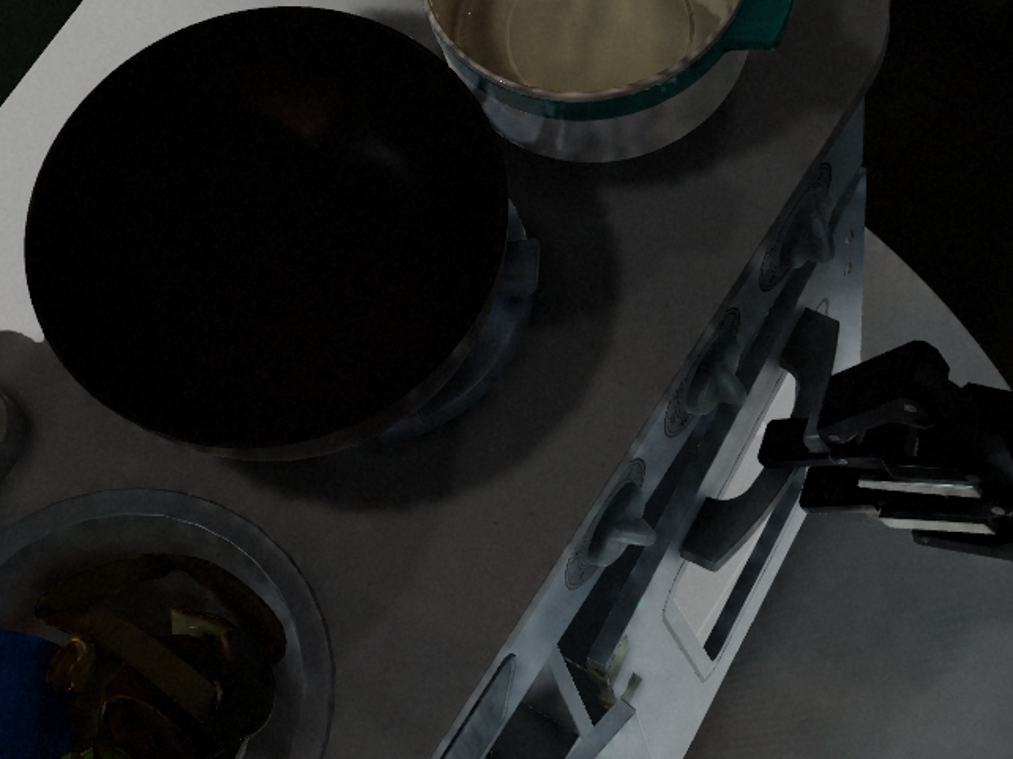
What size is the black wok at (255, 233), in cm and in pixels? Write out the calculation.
Real size ≈ 17.0 cm
Opposite edges: (25, 233), (508, 233)
Apparent size = 508 - 25 = 483 px
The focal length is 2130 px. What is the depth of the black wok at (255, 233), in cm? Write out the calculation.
Distance from the camera = focal length · real size / apparent size = 2130 · 17.0 / 483 = 75.0 cm
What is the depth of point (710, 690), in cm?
114.2
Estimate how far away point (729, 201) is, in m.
0.84
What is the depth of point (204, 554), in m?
0.82
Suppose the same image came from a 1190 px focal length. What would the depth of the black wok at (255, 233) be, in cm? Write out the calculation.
Distance from the camera = focal length · real size / apparent size = 1190 · 17.0 / 483 = 41.9 cm
